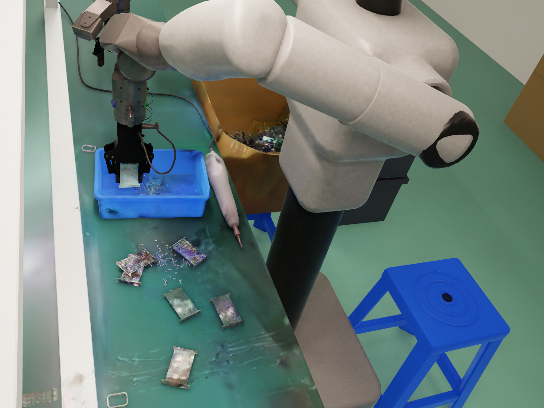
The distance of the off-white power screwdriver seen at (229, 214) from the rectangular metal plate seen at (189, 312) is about 249 mm.
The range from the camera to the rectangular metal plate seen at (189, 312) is 890 mm.
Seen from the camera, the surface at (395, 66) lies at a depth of 716 mm.
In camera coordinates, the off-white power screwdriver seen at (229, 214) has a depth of 1064 mm.
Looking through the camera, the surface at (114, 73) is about 834 mm away.
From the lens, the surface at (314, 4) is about 813 mm away.
